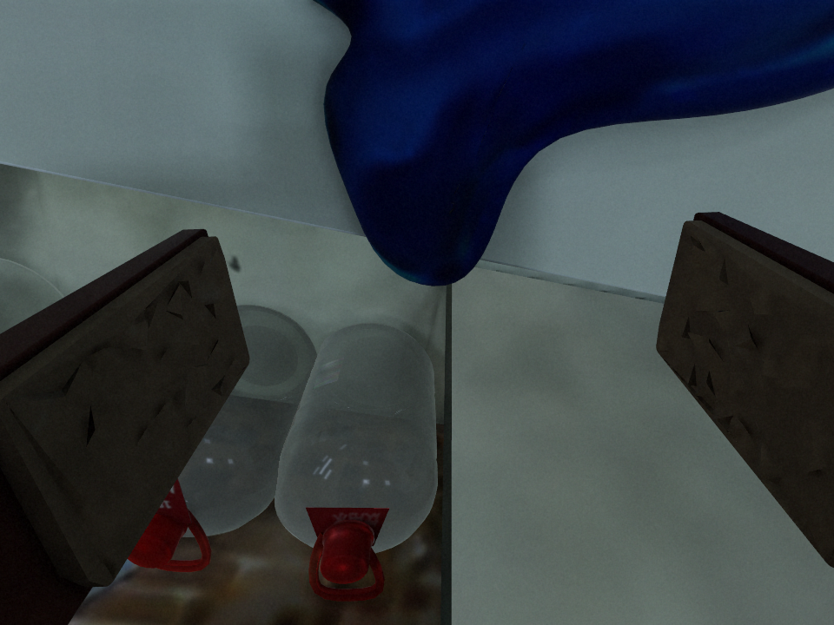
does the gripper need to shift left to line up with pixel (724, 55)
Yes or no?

No

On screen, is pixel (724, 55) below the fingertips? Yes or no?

No

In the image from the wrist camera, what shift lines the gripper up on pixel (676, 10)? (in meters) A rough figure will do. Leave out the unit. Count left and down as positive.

[-0.05, -0.04]

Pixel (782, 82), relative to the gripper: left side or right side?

right

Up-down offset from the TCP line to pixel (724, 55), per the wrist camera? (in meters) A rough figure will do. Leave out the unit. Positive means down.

-0.03

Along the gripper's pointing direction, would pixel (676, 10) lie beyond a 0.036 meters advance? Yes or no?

Yes

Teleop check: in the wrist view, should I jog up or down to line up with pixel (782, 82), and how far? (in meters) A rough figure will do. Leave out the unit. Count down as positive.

-0.03

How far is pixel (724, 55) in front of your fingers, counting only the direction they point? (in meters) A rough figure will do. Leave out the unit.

0.06

